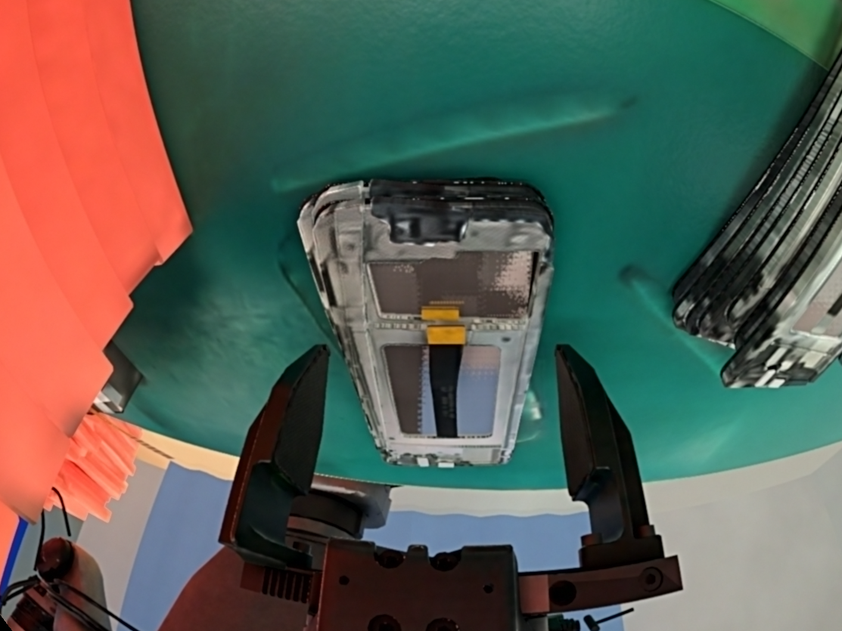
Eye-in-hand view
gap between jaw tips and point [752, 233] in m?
The fingertips are 0.122 meters from point [752, 233].
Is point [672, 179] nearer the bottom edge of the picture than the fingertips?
No.
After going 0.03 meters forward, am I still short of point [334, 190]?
No
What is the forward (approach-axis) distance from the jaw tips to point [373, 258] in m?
Still 0.005 meters.
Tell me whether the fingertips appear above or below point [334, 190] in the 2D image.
In the 2D image, the fingertips are below point [334, 190].
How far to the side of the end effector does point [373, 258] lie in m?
My estimate is 0.019 meters to the left.
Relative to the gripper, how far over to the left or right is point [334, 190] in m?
It comes to 0.029 meters to the left.
